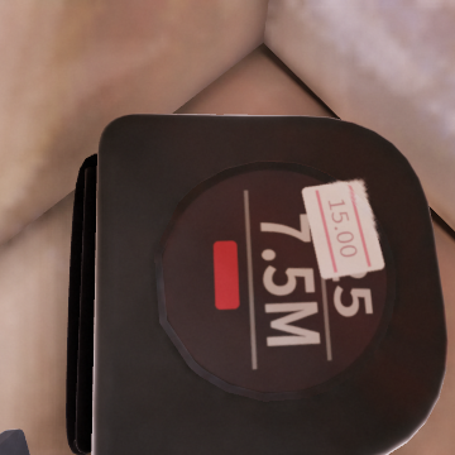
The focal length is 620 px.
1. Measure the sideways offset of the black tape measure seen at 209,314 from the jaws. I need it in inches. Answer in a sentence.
The arm's lateral step to align the jaws with the black tape measure seen at 209,314 is 0.5 in left.
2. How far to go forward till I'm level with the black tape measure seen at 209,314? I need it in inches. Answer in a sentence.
The approach depth from the fingertips to the black tape measure seen at 209,314 is about 1.0 in.
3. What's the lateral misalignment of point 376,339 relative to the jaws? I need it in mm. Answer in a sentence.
Measured sideways from the fingers, the position of point 376,339 is 23 mm right.
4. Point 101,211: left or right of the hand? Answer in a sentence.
The side of the gripper that point 101,211 is on is the left.
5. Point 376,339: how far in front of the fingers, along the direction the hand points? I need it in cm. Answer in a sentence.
In the pointing direction, the distance still to close between the jaws and point 376,339 is 2.5 cm.
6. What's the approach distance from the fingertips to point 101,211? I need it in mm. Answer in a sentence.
For the fingertips to be even with point 101,211, the arm must advance 41 mm.
